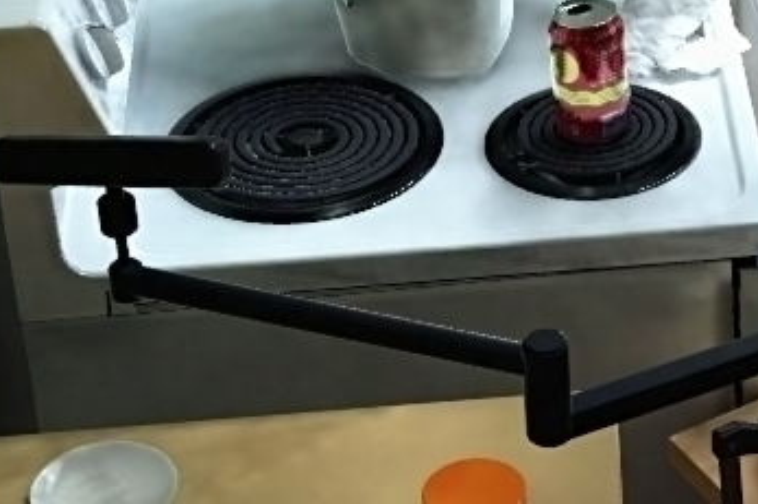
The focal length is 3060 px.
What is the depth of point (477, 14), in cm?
276.3
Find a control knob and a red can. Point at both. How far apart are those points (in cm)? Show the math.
Control knob: at (101, 57), depth ≈ 249.4 cm
Red can: at (575, 22), depth ≈ 263.5 cm
Offset in the image plane ≈ 38.1 cm
Depth offset = 263.5 - 249.4 = 14.1 cm
Total distance = √(offset in the image plane² + depth offset²) = √(38.1² + 14.1²) = 40.6 cm
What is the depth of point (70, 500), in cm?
228.1
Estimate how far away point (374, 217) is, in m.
2.611
